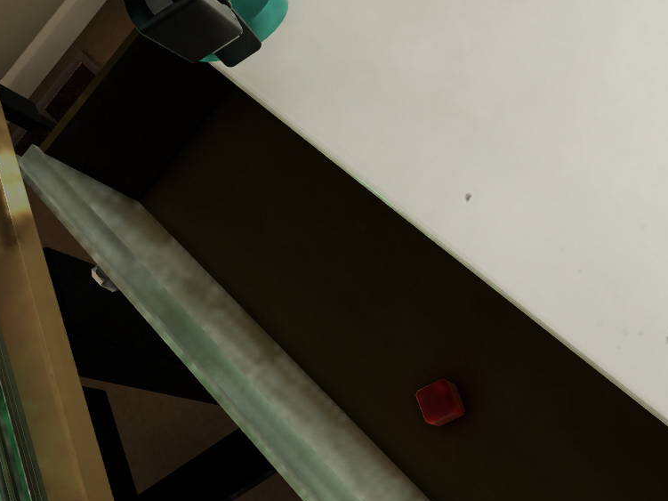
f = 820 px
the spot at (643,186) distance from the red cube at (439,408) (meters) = 0.28
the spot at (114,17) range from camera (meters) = 1.92
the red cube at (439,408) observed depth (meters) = 0.59
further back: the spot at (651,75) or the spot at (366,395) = spot at (366,395)
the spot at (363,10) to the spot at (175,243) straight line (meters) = 0.38
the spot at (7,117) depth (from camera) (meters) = 0.88
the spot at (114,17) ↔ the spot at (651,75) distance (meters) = 1.75
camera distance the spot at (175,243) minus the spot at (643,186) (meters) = 0.42
